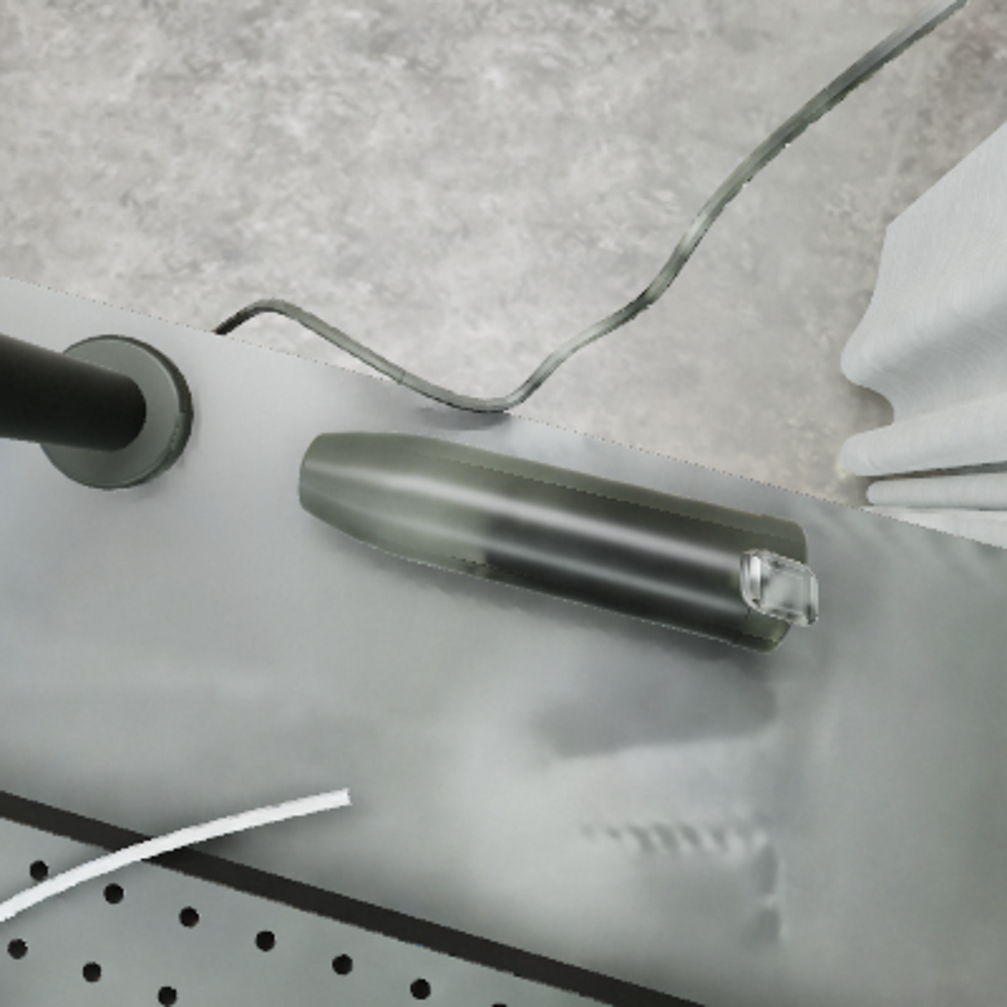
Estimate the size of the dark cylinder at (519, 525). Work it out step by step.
Real size: about 14.9 cm
Endpoints: (299, 475), (817, 595)
Apparent size = sqrt((817 - 299)^2 + (595 - 475)^2) = 532 px
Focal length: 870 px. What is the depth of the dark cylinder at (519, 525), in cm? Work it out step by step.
Depth = focal length * real size / apparent size = 870 * 14.9 / 532 = 24.4 cm
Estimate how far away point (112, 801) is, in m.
0.290
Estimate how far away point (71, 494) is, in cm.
29.4
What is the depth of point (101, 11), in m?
1.317
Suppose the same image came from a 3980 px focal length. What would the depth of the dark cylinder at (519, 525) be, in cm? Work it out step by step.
Depth = focal length * real size / apparent size = 3980 * 14.9 / 532 = 111.5 cm
